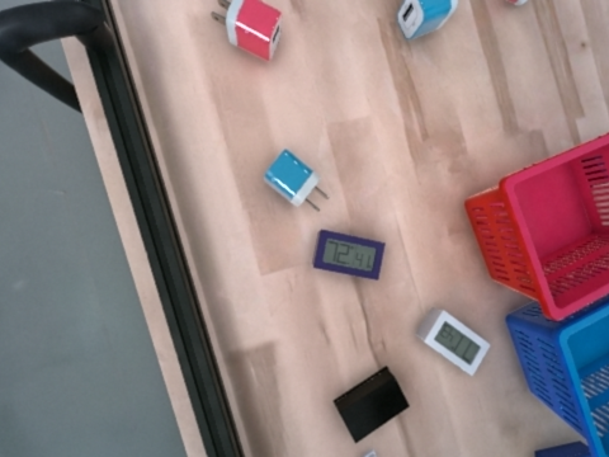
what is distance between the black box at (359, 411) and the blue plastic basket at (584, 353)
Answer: about 24.8cm
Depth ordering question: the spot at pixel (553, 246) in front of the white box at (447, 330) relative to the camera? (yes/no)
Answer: no
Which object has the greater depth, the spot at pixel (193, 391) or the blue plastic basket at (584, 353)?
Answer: the blue plastic basket at (584, 353)
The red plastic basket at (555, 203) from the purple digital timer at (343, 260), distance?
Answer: about 23.4cm
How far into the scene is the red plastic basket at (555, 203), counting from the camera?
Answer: about 24.7cm
